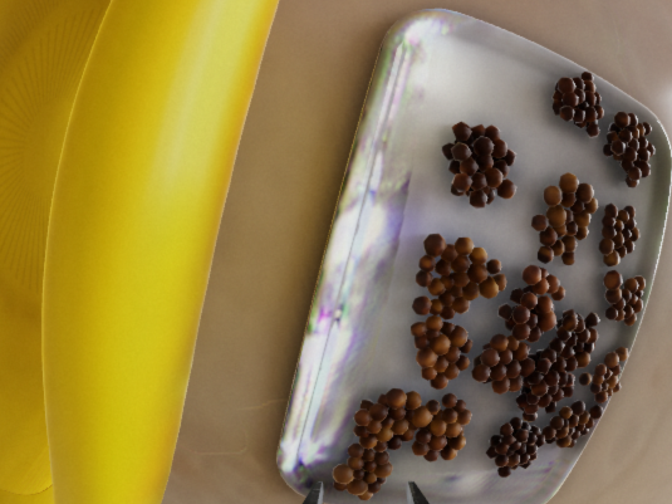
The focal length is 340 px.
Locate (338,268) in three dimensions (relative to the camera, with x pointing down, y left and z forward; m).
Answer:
(0.006, -0.001, 0.115)

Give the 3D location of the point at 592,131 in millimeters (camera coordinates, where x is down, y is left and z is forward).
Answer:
(-47, -97, 98)

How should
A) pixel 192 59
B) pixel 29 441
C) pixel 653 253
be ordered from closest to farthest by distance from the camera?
pixel 192 59, pixel 29 441, pixel 653 253

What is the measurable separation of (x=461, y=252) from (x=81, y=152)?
107mm

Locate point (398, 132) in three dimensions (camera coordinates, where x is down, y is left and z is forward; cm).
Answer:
(-4.1, -2.1, 11.1)

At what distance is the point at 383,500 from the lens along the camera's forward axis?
4.98 inches

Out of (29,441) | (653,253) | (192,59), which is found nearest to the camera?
(192,59)

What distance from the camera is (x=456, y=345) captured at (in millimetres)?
110

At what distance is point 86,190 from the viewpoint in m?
0.017

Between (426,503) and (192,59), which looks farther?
(426,503)

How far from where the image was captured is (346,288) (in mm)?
118

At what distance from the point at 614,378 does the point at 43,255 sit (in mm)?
277

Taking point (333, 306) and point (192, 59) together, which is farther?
point (333, 306)

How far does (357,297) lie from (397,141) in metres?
0.056

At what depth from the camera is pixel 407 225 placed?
0.114m

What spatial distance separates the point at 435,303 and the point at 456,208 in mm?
34

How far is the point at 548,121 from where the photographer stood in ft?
0.346

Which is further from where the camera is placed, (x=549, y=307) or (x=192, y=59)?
(x=549, y=307)

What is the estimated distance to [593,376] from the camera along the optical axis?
4.40 inches

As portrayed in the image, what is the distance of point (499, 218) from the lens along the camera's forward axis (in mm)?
111

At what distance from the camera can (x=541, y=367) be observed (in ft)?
0.336

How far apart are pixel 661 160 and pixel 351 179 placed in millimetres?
145

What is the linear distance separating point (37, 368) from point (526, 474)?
9.58 inches
